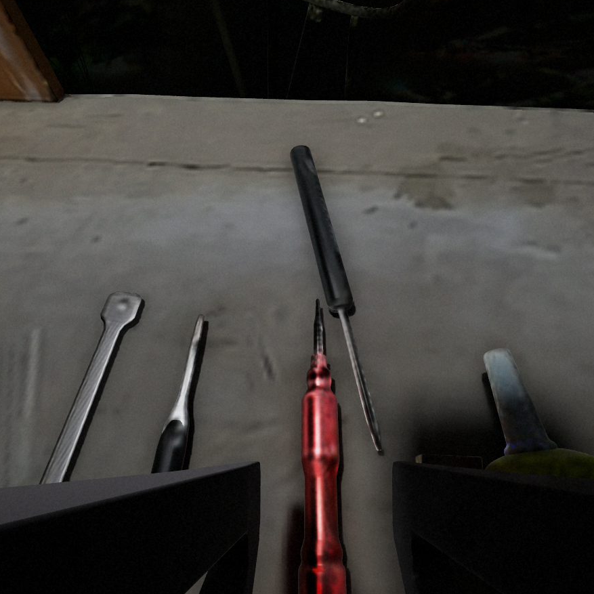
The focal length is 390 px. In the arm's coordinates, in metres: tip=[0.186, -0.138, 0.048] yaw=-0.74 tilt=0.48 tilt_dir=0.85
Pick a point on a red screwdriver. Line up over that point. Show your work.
Red screwdriver: pixel (317, 474)
Spot straight below the gripper: (324, 496)
Gap right in the image ≈ -0.002 m
Gap up in the image ≈ 0.005 m
Image right, in the arm's axes = (cos(yaw), sin(yaw)) = (cos(-0.74), sin(-0.74)) = (0.738, -0.674)
Image up, in the arm's axes = (-sin(yaw), cos(yaw)) = (0.674, 0.738)
Move = gap right × image right + gap up × image up = -0.002 × (0.738, -0.674) + 0.005 × (0.674, 0.738) = (0.002, 0.005) m
Target = tip + move = (0.186, -0.138) + (0.002, 0.005) = (0.188, -0.133) m
Distance to move = √(0.002² + 0.005²) = 0.005 m
Already lined up (within 0.02 m)? 0.005 < 0.02, so yes
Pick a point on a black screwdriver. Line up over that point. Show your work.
Black screwdriver: pixel (336, 285)
Spot straight below the gripper: (324, 496)
Gap right in the image ≈ 0.005 m
Gap up in the image ≈ 0.060 m
Image right, in the arm's axes = (cos(yaw), sin(yaw)) = (cos(-0.74), sin(-0.74)) = (0.738, -0.674)
Image up, in the arm's axes = (-sin(yaw), cos(yaw)) = (0.674, 0.738)
Move = gap right × image right + gap up × image up = 0.005 × (0.738, -0.674) + 0.060 × (0.674, 0.738) = (0.044, 0.041) m
Target = tip + move = (0.186, -0.138) + (0.044, 0.041) = (0.230, -0.097) m
Distance to move = √(0.044² + 0.041²) = 0.060 m
Already lined up (within 0.02 m)? 0.060 ≥ 0.02, so no
